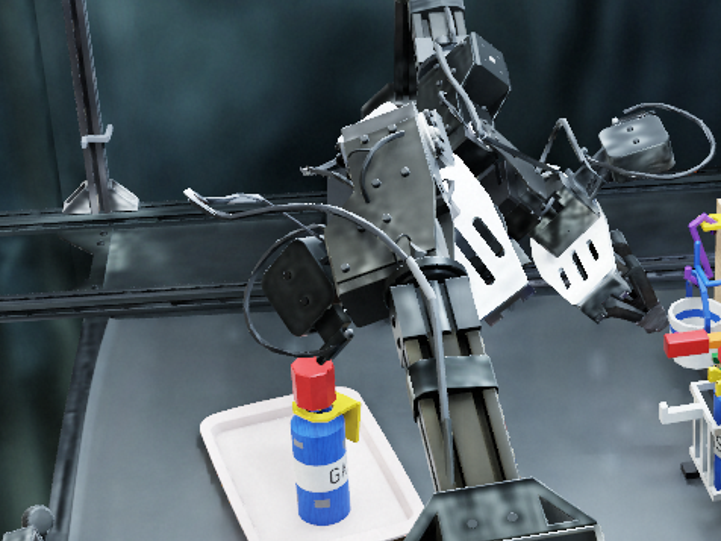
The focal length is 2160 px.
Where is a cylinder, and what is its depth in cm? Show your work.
Position in the image: (317, 509)
Endpoints: (294, 471), (348, 467)
Size in the image = √((348 - 294)² + (471 - 467)²) = 54 px
Real size ≈ 4.4 cm
Depth = focal length · real size / size in the image = 2160 · 4.4 / 54 = 176.0 cm
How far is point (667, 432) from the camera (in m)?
1.892
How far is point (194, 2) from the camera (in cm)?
212.6
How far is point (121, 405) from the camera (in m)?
1.944
